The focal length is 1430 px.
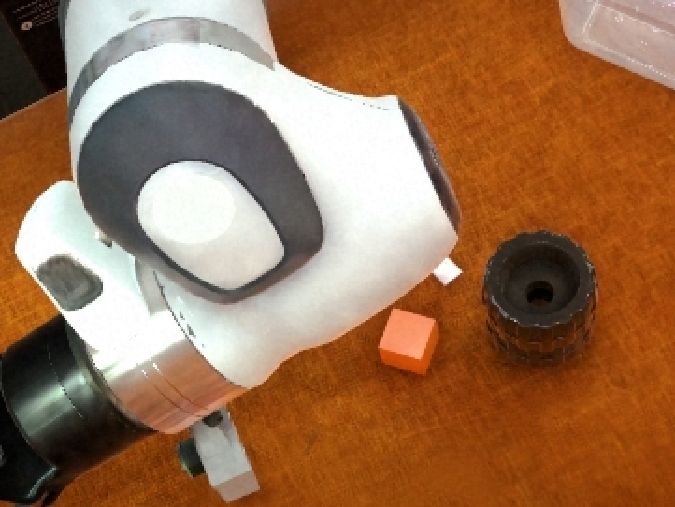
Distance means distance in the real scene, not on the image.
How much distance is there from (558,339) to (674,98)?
19.1 cm

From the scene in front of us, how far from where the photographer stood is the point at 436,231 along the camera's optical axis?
0.63 metres

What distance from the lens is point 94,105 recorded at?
57.8cm

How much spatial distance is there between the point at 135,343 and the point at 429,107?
31.3 centimetres

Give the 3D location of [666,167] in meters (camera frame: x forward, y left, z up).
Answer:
(0.849, -0.190, 0.050)

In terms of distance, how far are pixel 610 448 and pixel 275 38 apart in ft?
1.15

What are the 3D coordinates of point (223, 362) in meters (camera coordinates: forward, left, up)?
(0.648, 0.052, -0.049)

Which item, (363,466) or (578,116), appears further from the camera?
(578,116)

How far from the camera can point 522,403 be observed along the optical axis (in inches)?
31.53

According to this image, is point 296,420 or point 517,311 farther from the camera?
point 296,420

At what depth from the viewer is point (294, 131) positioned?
0.59 m

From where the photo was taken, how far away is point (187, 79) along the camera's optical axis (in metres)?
0.57

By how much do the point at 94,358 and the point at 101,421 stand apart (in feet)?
0.12

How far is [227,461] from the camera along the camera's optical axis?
0.73 m

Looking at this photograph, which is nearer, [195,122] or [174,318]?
[195,122]

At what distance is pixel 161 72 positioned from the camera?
0.57 meters

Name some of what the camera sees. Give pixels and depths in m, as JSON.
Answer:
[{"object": "small orange cube", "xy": [399, 337], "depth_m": 0.799}, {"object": "toy wheel", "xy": [509, 311], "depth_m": 0.757}]

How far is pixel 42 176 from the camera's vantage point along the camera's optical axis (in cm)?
91.9
